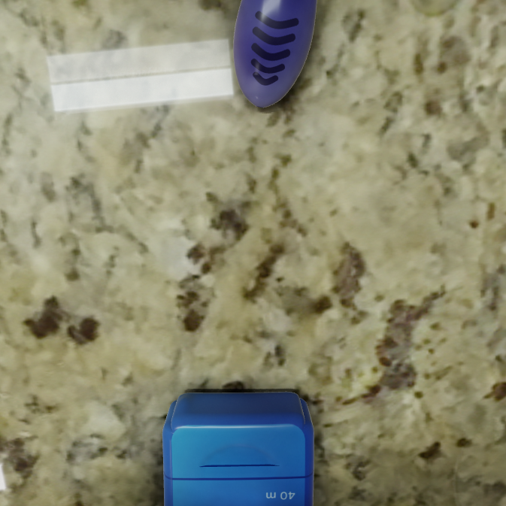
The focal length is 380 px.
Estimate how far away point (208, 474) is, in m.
0.099
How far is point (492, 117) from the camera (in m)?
0.101
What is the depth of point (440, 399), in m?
0.113
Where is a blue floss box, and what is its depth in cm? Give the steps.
Location: (262, 504)
Endpoints: (163, 487), (313, 487)
Apparent span = 313 - 163 = 150 px
Real span: about 4.0 cm
Depth = focal length * real span / apparent span = 380 * 4.0 / 150 = 10.1 cm
